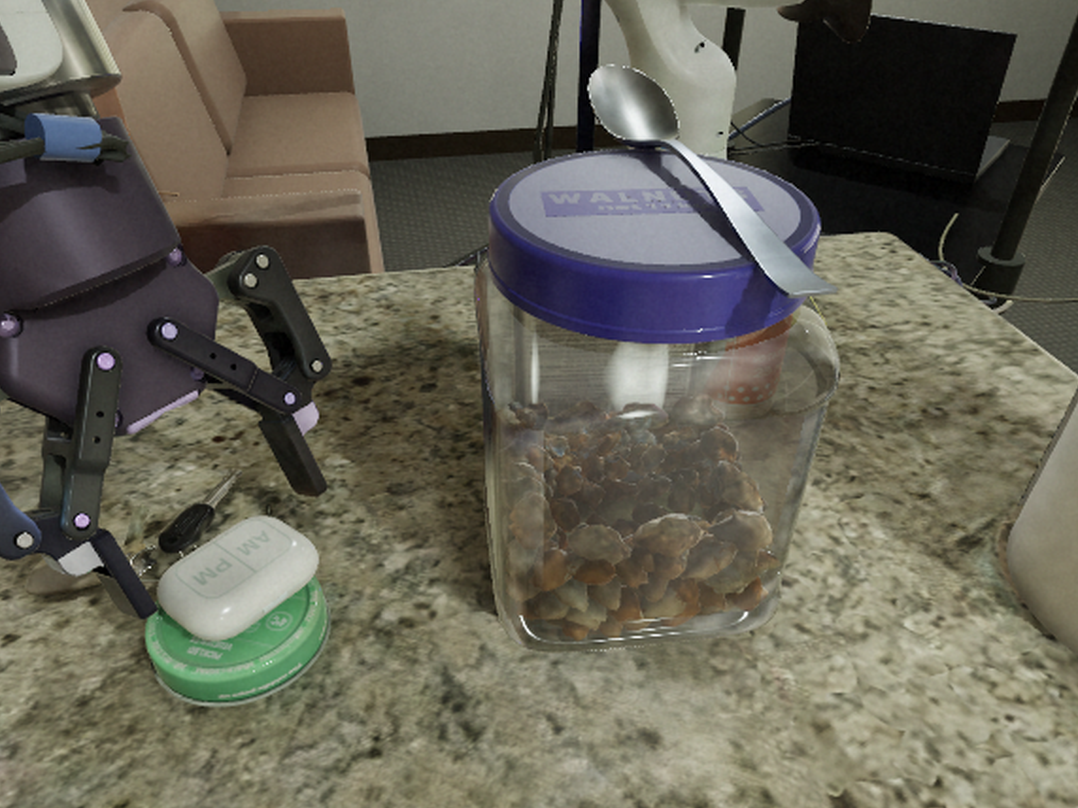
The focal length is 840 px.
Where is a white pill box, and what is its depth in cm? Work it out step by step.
Location: (270, 554)
Edge pixels: (176, 620), (299, 532)
Span in pixels = √((299 − 176)² + (620 − 532)²) = 151 px
Actual span ≈ 5.8 cm
Distance = focal length × actual span / span in pixels = 840 × 5.8 / 151 = 32.3 cm
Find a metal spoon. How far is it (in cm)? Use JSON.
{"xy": [640, 102], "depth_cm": 34.9}
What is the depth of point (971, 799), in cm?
30.4
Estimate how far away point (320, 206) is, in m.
1.45
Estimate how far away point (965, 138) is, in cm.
138.1
